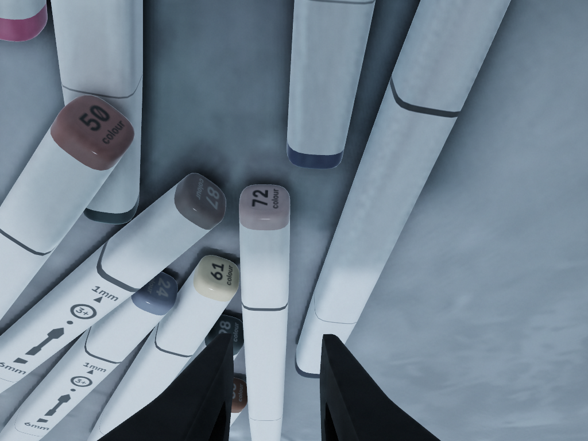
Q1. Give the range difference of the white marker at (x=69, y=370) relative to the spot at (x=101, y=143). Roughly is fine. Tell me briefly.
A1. By about 8 cm.

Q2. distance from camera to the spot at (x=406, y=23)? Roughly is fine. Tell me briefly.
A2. 10 cm or so.

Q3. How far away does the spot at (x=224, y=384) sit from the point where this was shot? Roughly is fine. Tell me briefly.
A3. Looks like 10 cm.

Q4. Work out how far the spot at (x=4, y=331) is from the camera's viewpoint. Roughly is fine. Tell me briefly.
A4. 18 cm, roughly.

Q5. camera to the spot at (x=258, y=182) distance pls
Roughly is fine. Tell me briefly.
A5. 13 cm from the camera.

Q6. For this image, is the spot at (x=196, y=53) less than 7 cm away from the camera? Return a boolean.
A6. False

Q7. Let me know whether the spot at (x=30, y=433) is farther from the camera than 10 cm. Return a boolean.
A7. True

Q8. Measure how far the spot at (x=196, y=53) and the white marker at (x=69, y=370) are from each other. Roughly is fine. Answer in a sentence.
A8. That's roughly 12 cm.

